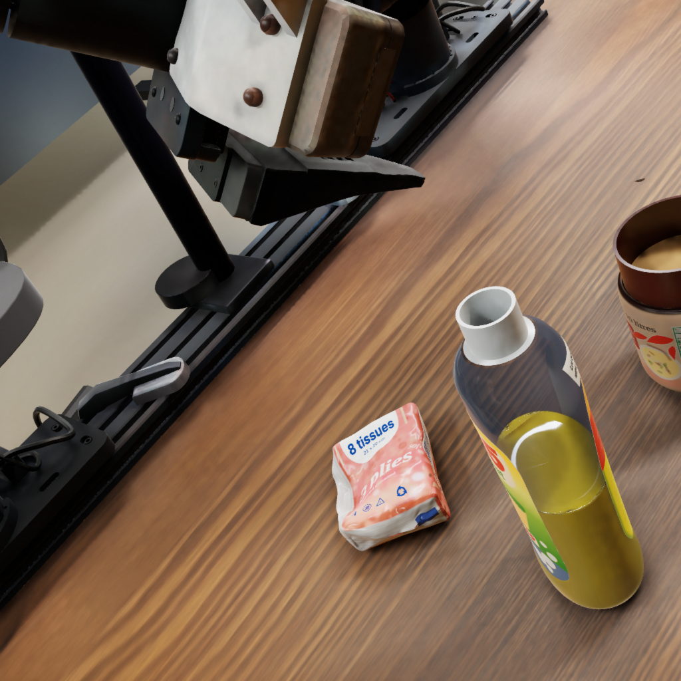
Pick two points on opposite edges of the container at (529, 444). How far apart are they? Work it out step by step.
Physical size: about 4.4 cm
Opposite edges: (496, 471), (595, 425)
Size in pixels = sqrt((595 - 496)^2 + (471 - 425)^2) = 109 px
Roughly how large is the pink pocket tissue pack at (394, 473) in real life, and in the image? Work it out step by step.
Physical size: about 5.6 cm
Opposite edges: (337, 494), (434, 459)
Size in pixels = sqrt((434 - 337)^2 + (494 - 459)^2) = 103 px
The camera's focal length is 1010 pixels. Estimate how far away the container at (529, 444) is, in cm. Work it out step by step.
Depth = focal length * physical size / size in pixels = 1010 * 4.4 / 109 = 40.8 cm
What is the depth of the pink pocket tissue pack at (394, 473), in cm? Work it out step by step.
Depth = focal length * physical size / size in pixels = 1010 * 5.6 / 103 = 54.9 cm
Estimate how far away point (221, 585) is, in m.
0.544
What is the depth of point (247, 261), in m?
0.732
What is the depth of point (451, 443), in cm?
55.4
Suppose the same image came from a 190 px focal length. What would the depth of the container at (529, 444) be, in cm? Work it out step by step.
Depth = focal length * physical size / size in pixels = 190 * 4.4 / 109 = 7.7 cm
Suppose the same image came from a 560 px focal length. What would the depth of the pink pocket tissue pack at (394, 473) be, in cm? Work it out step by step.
Depth = focal length * physical size / size in pixels = 560 * 5.6 / 103 = 30.4 cm
